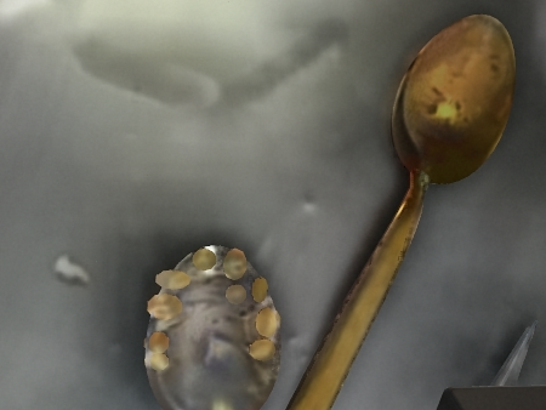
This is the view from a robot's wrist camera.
Operator: Which has more distance from the camera: the spot at <35, 50> or the spot at <468, 169>?
Robot: The spot at <468, 169>
Operator: What is the distance between the camera and the gold spoon at <448, 90>?
Robot: Around 189 mm
Operator: Is the spot at <29, 353> at a shallower depth than the spot at <458, 172>? Return a boolean.
Robot: True
Operator: the spot at <501, 325> vs the spot at <47, 13>, which is further away
Robot: The spot at <501, 325>
Operator: how far away is the steel spoon at <235, 341> from the camera in this shot
Robot: Around 165 mm
Operator: How far is it from the spot at <468, 169> over to the spot at <29, 353>?
Robot: Around 176 mm
